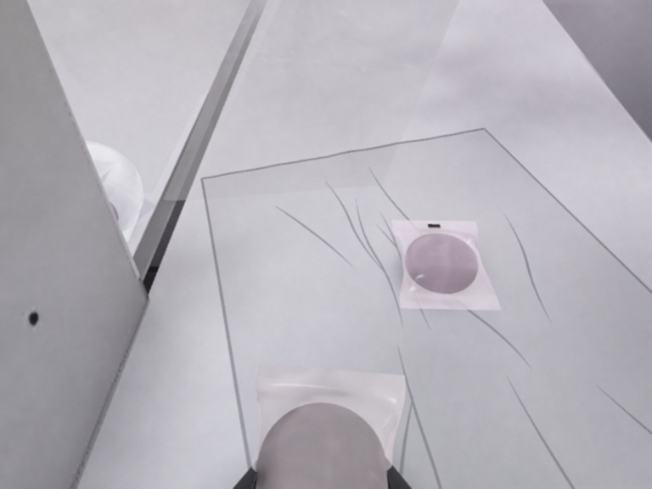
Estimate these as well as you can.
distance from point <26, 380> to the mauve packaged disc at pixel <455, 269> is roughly 227mm
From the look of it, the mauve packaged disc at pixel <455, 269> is 302mm from the camera.
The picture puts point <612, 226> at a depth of 367mm.
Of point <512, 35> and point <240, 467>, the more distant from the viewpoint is point <512, 35>.
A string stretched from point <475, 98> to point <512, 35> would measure 185mm.
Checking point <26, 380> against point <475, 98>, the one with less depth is point <26, 380>.
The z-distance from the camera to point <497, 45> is 605mm.
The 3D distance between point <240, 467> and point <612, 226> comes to 308mm.
